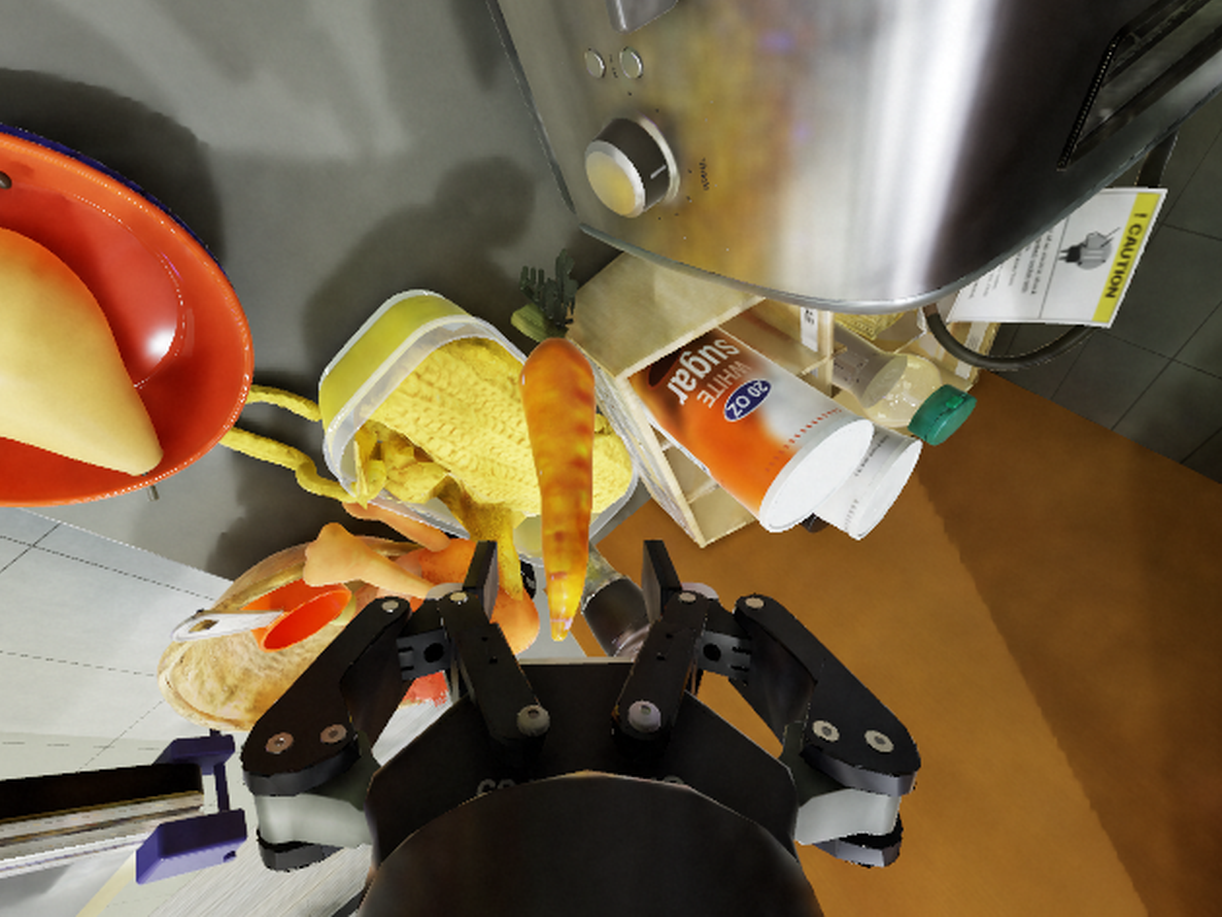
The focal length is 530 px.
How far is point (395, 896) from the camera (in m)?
0.069
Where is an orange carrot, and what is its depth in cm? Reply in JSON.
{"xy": [556, 377], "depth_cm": 24.9}
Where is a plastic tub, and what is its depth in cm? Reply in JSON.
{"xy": [360, 379], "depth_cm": 26.2}
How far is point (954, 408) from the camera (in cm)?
35.2
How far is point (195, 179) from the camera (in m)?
0.219
